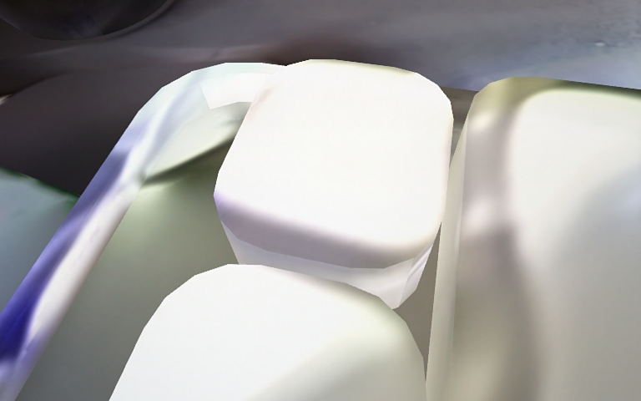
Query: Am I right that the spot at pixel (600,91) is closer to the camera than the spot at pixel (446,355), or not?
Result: No.
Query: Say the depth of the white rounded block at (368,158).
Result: 4.6 inches.
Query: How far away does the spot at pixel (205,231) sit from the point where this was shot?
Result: 5.6 inches.
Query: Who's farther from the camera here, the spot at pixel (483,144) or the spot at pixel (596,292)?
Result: The spot at pixel (483,144).
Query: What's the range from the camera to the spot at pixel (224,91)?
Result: 6.8 inches.
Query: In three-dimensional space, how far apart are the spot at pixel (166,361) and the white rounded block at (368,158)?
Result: 2.7 inches.
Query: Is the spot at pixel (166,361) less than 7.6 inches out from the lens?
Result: Yes.
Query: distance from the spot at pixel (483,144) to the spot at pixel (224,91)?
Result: 4.1 inches.
